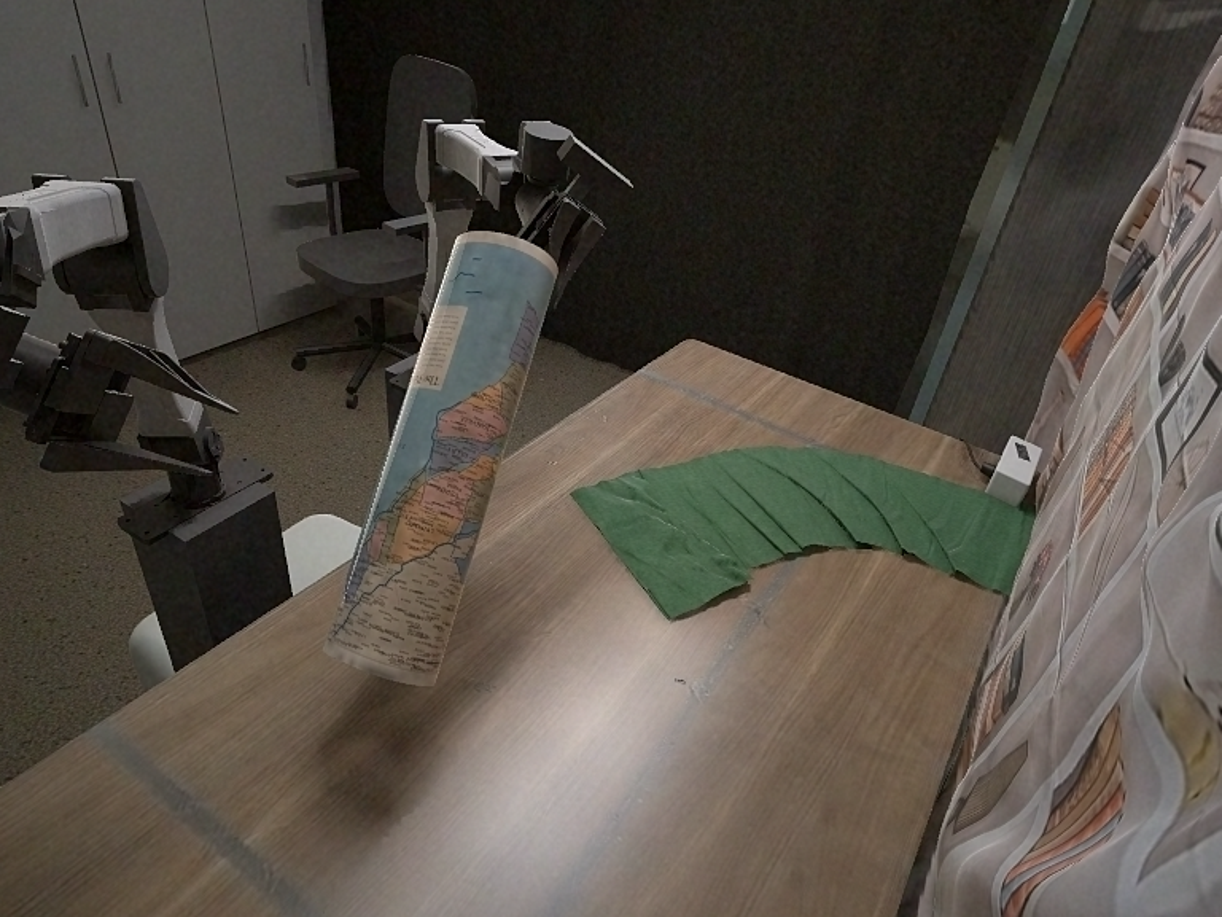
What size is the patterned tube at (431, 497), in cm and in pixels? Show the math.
Physical span ≈ 44.8 cm
Opposite edges: (376, 674), (513, 235)
Apparent span = √((513 − 376)² + (674 − 235)²) = 460 px
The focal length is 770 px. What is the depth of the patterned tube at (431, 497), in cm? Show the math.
Distance = focal length × physical span / apparent span = 770 × 44.8 / 460 = 75.0 cm
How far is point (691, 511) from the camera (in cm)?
117.2
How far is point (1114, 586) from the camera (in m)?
0.619
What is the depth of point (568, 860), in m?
0.720
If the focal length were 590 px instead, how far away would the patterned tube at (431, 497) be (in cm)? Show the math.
Distance = focal length × physical span / apparent span = 590 × 44.8 / 460 = 57.5 cm
